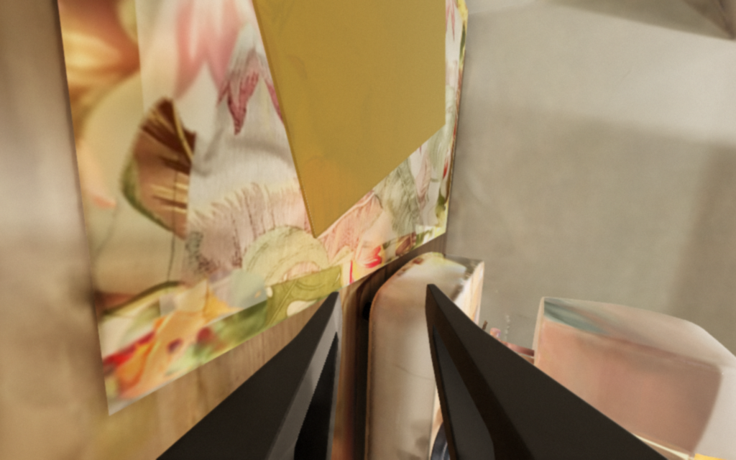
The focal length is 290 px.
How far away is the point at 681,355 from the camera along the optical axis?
0.20m

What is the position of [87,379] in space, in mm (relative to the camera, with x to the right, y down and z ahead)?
(-96, 51, 101)

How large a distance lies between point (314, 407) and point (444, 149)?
402 mm

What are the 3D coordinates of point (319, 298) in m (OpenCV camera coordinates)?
(-0.034, 0.049, 0.209)

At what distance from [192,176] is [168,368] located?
8.0 centimetres

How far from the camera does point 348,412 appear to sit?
281 mm

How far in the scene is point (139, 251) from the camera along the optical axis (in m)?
0.11

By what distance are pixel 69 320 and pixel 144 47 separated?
93 mm

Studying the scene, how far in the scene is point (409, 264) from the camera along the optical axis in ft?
1.00

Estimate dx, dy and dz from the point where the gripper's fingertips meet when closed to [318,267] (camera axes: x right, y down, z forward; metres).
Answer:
(-0.040, -0.002, 0.086)

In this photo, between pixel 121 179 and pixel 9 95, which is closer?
pixel 9 95

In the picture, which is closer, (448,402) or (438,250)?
(448,402)

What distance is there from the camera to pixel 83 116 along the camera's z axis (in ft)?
0.29

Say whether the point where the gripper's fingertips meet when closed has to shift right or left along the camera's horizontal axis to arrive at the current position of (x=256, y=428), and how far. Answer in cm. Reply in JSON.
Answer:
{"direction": "left", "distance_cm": 2.5}

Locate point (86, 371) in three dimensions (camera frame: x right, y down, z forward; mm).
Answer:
(-96, 48, 100)

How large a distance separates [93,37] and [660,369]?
344 mm

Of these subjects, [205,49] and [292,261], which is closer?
[205,49]

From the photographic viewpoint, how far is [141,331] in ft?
0.36

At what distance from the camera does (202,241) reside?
5.00 inches

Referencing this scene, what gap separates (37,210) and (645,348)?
1.092 ft

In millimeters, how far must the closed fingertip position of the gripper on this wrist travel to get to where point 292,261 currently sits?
82

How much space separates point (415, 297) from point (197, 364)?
15.9 cm

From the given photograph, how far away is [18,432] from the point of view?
0.289 feet

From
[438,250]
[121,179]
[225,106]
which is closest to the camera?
[121,179]

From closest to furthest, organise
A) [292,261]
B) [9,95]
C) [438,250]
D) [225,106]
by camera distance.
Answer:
[9,95] → [225,106] → [292,261] → [438,250]

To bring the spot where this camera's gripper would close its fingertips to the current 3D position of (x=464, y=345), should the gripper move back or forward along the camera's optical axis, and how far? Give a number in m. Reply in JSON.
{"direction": "back", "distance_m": 0.046}

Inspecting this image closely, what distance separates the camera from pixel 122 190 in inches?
3.93
